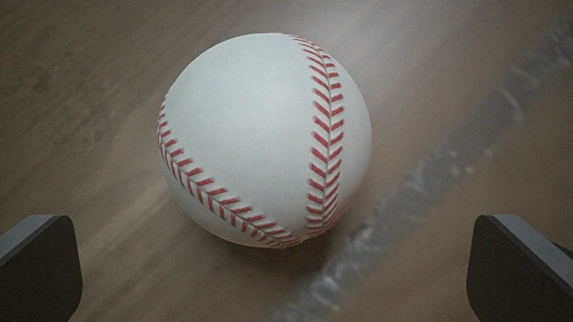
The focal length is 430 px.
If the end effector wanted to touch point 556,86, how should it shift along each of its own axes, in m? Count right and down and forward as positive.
[0.125, -0.021, 0.109]
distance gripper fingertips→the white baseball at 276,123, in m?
0.034
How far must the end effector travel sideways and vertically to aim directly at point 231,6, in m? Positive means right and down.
[-0.024, -0.056]
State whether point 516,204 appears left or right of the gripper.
right
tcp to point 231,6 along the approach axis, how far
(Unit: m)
0.130
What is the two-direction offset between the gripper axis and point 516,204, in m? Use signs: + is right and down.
[0.102, 0.026]
